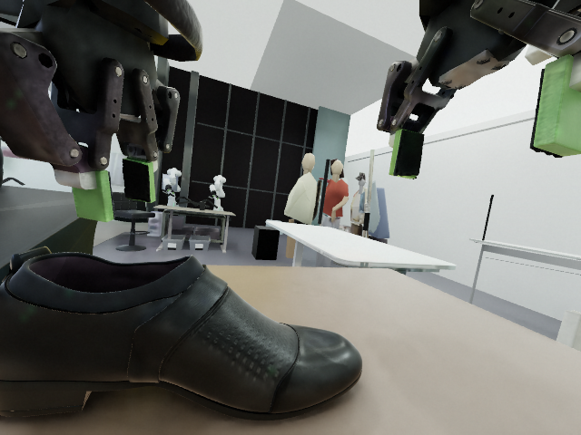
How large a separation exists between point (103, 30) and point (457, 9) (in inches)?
8.65

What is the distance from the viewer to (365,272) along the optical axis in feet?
1.85

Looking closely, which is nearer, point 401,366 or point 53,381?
point 53,381

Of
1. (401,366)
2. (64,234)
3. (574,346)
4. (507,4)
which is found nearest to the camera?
(507,4)

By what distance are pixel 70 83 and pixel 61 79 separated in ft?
0.03

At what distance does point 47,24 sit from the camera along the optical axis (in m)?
0.11

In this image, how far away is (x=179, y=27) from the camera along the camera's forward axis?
0.390 ft

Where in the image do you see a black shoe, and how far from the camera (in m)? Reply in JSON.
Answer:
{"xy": [124, 341], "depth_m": 0.137}

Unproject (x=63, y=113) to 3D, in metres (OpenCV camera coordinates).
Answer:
(-0.137, -0.063, 0.134)

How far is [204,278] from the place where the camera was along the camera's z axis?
0.530 ft

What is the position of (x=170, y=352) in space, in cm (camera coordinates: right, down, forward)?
(-7.6, 8.6, 14.0)

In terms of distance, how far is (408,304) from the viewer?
0.40 meters

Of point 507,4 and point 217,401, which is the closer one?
point 507,4

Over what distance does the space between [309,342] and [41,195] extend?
0.44m

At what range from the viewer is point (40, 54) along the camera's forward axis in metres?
0.10

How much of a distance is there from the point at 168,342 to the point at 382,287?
42.9 cm

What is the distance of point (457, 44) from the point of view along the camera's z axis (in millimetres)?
141

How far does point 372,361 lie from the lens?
0.23 meters
